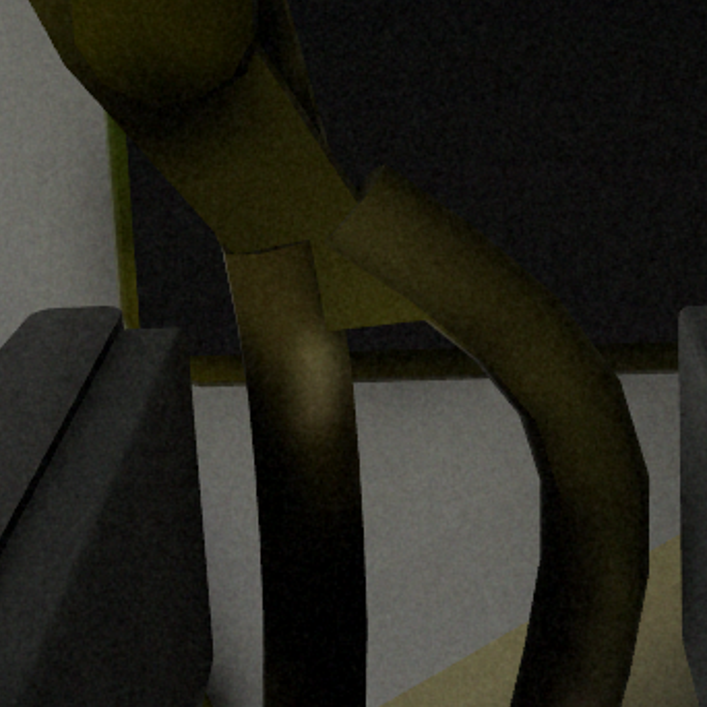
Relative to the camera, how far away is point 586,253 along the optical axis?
0.172m

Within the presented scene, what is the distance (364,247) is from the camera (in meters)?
0.085

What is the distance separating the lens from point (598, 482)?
0.088 metres

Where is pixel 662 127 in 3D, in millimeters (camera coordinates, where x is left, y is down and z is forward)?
(-28, -20, 167)

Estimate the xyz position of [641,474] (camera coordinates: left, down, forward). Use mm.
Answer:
(-14, 6, 90)

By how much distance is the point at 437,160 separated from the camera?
0.557ft

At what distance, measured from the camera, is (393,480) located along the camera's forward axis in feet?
0.632

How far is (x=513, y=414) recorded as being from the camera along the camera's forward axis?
0.621 feet

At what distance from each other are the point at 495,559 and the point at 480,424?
0.050 ft

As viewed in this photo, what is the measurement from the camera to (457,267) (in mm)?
85

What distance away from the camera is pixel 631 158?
0.169 meters

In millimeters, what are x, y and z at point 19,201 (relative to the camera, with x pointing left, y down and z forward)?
(33, -15, 184)

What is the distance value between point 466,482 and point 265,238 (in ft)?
0.358

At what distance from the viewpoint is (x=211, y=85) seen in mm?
83

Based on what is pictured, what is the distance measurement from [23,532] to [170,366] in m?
0.018

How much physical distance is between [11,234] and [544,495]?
10.6 cm

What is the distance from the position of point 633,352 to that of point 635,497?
8.8cm
